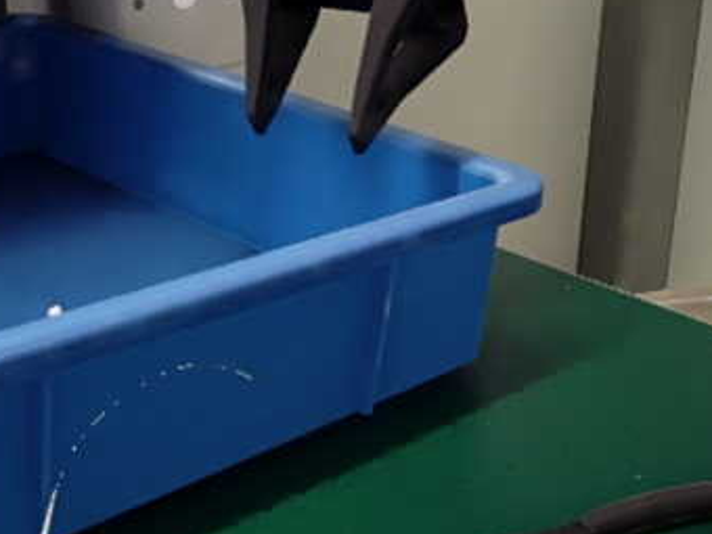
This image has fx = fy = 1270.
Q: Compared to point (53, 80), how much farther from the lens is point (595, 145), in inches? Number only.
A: 18.9
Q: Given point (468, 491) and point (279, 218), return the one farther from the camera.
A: point (279, 218)
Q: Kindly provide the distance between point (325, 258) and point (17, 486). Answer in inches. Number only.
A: 4.4
